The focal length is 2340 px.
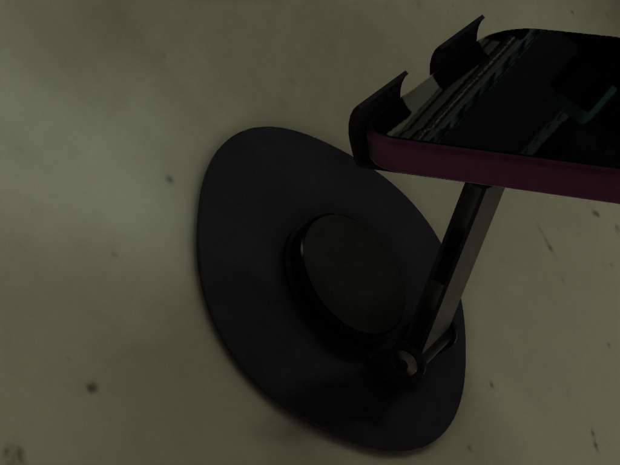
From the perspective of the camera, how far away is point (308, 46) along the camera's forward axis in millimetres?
605

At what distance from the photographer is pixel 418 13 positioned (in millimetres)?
643

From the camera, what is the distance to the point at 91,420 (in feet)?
1.634

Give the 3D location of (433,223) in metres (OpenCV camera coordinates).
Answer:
(0.032, -0.002, 0.605)

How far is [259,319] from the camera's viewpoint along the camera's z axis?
0.543 metres

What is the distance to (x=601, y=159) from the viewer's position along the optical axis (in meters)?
0.479

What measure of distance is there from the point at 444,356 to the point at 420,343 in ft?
0.085

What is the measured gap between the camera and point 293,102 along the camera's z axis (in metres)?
0.590

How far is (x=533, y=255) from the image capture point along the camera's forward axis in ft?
2.053

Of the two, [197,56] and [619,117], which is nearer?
[619,117]

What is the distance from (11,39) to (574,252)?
7.13 inches

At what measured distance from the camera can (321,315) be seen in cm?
55.1

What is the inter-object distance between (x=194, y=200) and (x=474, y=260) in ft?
0.221

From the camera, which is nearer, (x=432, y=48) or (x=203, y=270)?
(x=203, y=270)

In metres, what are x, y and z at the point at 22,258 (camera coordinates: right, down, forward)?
(-0.062, 0.006, 0.507)

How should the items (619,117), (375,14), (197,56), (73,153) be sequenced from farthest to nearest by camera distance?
(375,14) → (197,56) → (73,153) → (619,117)

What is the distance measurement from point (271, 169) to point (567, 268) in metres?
0.104

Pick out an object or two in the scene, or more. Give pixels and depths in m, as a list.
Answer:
- round dark phone stand (284, 217): 0.565 m
